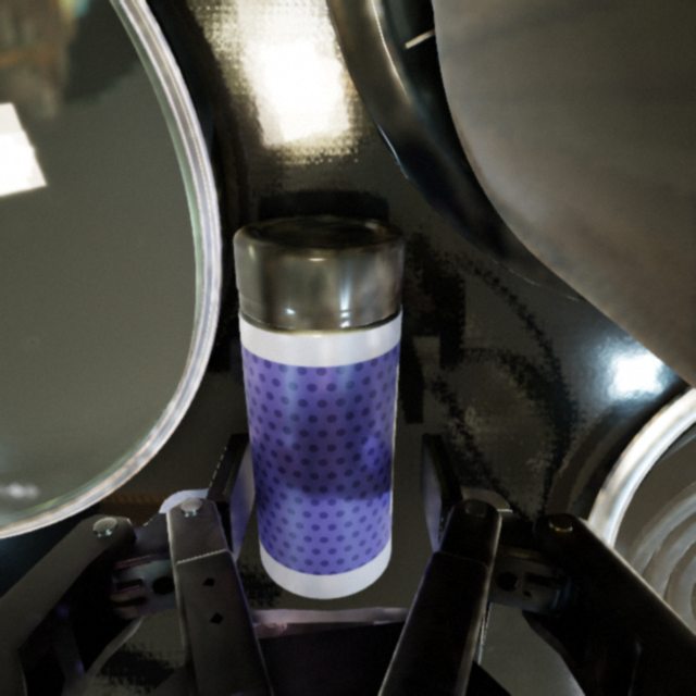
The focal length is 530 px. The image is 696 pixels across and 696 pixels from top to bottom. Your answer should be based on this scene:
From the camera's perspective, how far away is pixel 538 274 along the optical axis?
16.4 cm

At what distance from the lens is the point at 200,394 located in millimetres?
182

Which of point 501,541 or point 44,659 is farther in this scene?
point 501,541

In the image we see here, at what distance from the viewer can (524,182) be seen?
89 millimetres

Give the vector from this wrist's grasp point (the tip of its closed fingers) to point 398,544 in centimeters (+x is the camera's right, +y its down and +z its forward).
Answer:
(2.4, 4.4, 3.6)

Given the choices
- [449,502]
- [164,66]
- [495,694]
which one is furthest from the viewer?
[449,502]

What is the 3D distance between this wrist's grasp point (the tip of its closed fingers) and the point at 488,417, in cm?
5.6

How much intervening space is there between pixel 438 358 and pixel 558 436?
5.6 cm

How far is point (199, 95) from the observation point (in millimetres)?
136

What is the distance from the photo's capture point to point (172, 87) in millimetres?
117

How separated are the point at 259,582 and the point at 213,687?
0.486 ft

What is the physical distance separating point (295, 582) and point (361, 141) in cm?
13.1

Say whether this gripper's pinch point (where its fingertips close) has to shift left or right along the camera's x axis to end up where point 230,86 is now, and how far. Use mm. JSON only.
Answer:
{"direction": "left", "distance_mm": 29}

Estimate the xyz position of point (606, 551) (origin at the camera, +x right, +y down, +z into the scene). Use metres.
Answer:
(0.056, 0.044, 0.114)

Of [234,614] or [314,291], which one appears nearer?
[234,614]

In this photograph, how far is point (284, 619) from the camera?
102mm

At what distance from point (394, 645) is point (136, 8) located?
0.450 ft

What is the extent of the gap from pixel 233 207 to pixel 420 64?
0.215 ft

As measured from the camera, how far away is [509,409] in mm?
188

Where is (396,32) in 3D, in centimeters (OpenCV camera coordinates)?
(1.3, -8.4, 14.0)

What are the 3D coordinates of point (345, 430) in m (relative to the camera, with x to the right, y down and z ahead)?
(-0.001, 0.021, 0.137)

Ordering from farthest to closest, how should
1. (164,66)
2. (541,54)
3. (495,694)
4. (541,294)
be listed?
1. (541,294)
2. (164,66)
3. (495,694)
4. (541,54)

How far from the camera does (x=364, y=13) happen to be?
0.437ft

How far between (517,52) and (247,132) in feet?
0.309

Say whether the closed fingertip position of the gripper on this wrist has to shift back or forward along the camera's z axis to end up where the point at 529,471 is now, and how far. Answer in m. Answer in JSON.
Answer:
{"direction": "forward", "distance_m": 0.022}

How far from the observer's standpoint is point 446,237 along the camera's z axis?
0.161 metres

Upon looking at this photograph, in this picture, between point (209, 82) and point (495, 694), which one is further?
point (209, 82)
